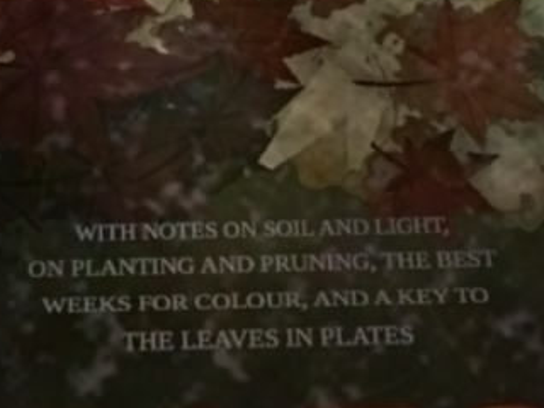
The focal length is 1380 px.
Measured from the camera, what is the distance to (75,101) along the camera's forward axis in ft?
0.727

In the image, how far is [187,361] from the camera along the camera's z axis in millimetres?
209

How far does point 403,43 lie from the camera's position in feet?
0.754

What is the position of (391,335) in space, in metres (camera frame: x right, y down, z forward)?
(0.018, 0.020, 0.213)

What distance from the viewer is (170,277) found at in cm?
21.3

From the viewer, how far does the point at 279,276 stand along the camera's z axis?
215 millimetres

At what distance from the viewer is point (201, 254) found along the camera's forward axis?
21.5 centimetres

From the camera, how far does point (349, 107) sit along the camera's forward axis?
225 millimetres

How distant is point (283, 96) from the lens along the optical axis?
0.738 ft

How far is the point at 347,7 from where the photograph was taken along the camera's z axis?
23.1cm
